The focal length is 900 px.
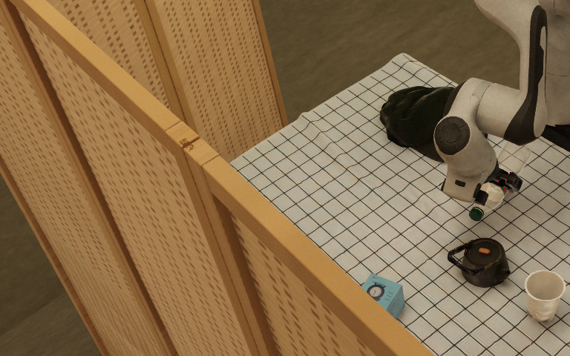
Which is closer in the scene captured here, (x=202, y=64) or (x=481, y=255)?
(x=481, y=255)

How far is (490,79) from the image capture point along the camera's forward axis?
338.5cm

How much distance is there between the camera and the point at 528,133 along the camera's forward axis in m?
1.655

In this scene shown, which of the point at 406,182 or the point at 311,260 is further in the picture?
the point at 406,182

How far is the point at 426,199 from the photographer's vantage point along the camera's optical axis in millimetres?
2013

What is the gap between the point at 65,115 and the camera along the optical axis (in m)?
1.265

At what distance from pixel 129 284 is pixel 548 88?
1.058 m

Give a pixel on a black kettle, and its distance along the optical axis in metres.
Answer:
(468, 268), 1.766 metres

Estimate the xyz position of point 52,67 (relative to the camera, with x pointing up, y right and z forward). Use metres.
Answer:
(0.142, -0.299, 1.158)

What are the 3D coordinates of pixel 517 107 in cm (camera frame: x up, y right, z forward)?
(13.0, 42.6, 164.9)

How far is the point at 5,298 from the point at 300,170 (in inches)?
54.41

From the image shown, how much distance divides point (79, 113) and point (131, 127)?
237mm

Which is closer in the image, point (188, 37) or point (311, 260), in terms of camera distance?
point (311, 260)

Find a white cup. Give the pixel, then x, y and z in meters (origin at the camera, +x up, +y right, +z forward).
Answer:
[545,293], at (-0.226, 0.509, 1.761)

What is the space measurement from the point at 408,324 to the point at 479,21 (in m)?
2.137

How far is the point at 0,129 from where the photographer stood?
5.573 ft

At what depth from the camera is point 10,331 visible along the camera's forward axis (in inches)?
115.33

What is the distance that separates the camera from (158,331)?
1.652 m

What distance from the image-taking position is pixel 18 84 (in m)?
1.385

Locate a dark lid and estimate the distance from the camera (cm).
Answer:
(483, 253), 181.3 cm
